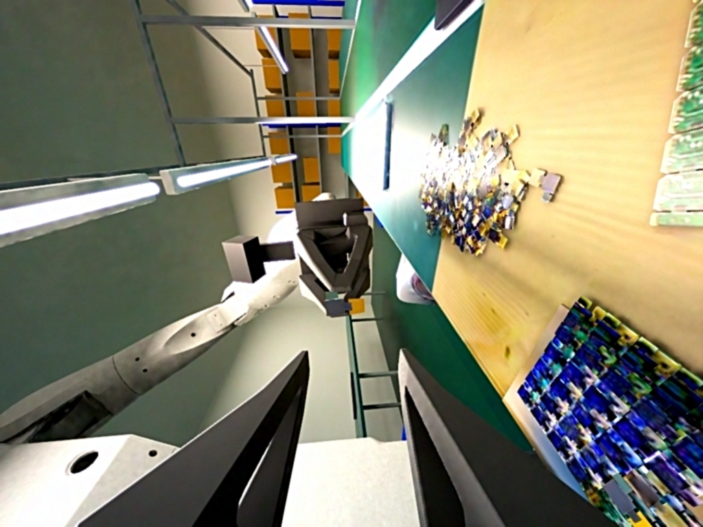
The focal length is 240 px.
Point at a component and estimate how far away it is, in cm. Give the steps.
Location: (338, 303)
Endpoints: (325, 303), (364, 301)
Apparent size = sqrt((364 - 325)**2 + (303 - 301)**2) = 39 px
Physical size ~ 2.6 cm
Distance from the camera = focal length * physical size / apparent size = 240 * 2.6 / 39 = 16.0 cm
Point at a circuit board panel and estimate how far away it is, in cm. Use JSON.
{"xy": [583, 373], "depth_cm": 15.6}
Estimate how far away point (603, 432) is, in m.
0.144
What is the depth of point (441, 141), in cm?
34.5
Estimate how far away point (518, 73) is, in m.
0.202
